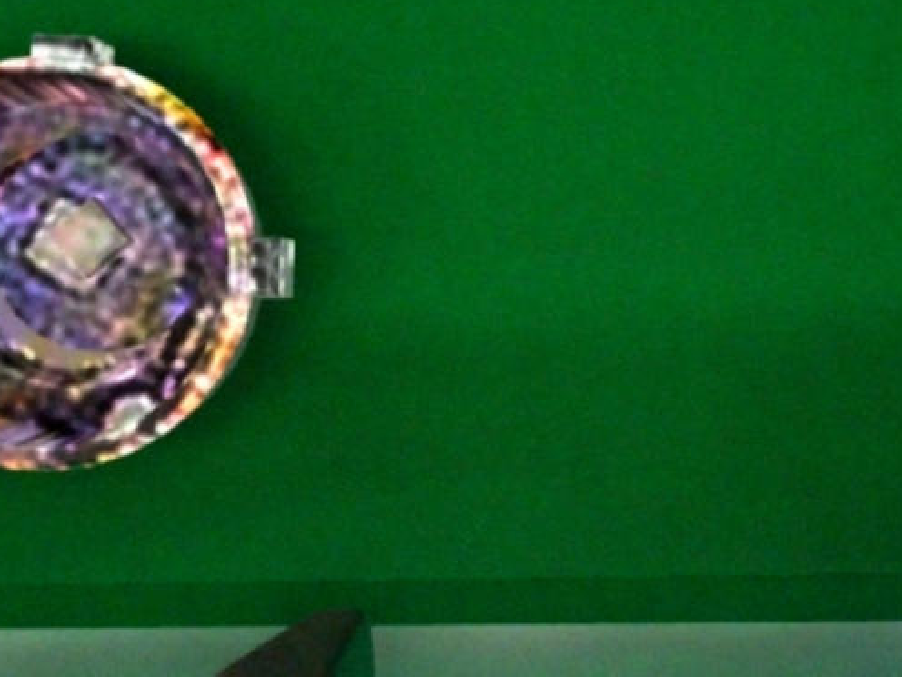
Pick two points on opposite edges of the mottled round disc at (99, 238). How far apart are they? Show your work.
Physical size ≈ 2.1 cm
Endpoints: (91, 351), (108, 132)
Size in pixels = √((108 − 91)² + (351 − 132)²) = 220 px
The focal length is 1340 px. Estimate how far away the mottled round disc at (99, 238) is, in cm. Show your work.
Distance = focal length × physical size / size in pixels = 1340 × 2.1 / 220 = 12.8 cm
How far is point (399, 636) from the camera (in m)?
0.13
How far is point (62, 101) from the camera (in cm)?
13.0
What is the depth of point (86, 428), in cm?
12.8
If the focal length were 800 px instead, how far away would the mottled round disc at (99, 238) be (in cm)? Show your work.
Distance = focal length × physical size / size in pixels = 800 × 2.1 / 220 = 7.6 cm
